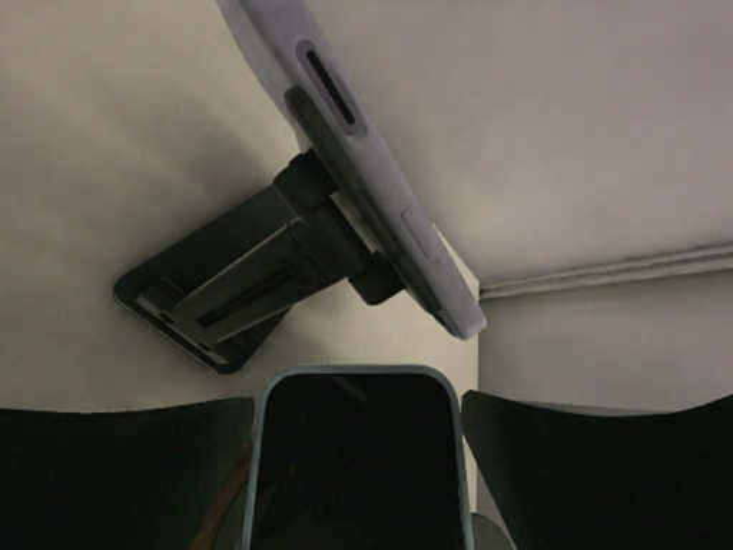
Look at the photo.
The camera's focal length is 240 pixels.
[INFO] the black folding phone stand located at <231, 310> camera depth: 10.2 cm.
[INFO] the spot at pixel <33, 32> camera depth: 10.9 cm.
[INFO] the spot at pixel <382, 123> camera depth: 30.2 cm.
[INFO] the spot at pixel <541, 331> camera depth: 42.2 cm.
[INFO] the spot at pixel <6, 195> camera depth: 9.5 cm.
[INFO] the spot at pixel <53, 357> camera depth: 9.5 cm.
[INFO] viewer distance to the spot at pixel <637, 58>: 20.8 cm.
